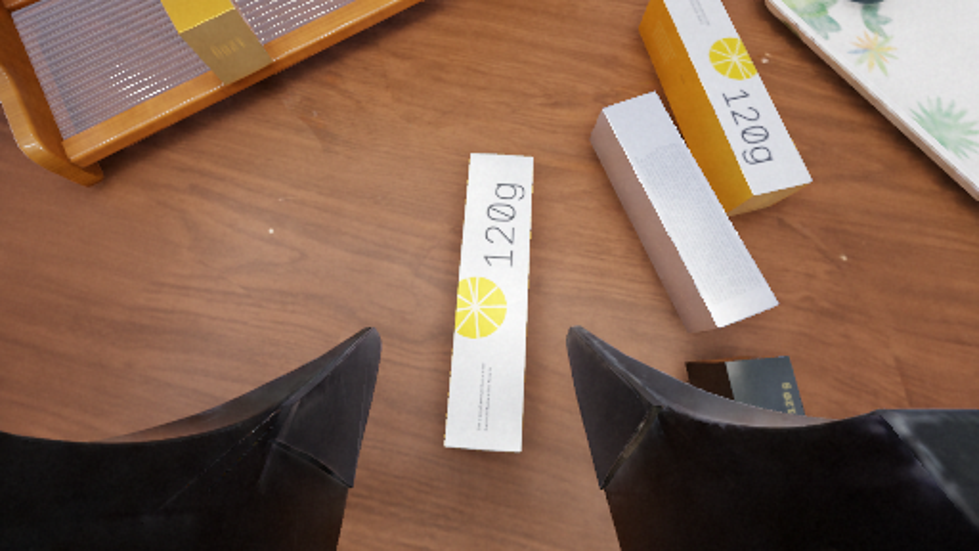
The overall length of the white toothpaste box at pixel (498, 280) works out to 18.4 centimetres.
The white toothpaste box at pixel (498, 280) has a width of 4.3 centimetres.
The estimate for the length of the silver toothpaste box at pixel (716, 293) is 16.6 centimetres.
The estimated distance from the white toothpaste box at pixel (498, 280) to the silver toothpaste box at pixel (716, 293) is 13.6 centimetres.
